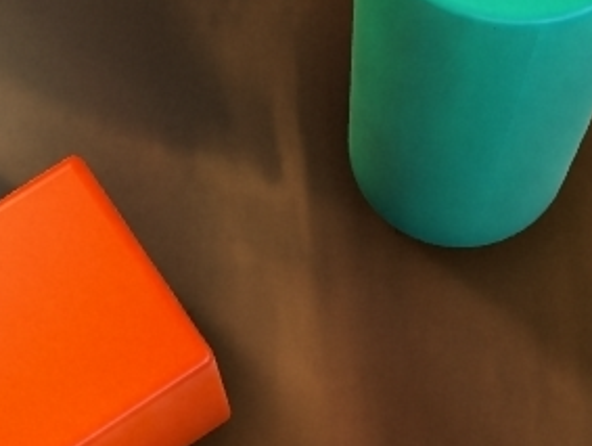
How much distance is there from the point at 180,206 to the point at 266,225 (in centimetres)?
1.2

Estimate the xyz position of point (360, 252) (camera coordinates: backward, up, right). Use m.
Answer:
(-0.179, -0.004, 0.008)

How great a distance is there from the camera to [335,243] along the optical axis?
17.9 cm

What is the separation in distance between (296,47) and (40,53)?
0.115ft

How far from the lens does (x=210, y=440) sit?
171 millimetres

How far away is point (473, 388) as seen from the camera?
0.566ft

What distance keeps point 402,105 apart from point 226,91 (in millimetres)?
47

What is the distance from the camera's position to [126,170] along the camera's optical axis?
0.18m

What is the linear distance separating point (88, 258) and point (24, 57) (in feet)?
0.17

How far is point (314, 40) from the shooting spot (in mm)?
189

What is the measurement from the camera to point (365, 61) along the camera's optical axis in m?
0.15

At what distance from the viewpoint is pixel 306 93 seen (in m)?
0.19

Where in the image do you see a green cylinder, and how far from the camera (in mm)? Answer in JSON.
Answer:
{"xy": [524, 5], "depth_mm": 120}

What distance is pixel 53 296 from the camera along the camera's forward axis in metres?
0.14

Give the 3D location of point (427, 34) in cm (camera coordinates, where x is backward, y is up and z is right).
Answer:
(-12.7, 1.7, 1.2)
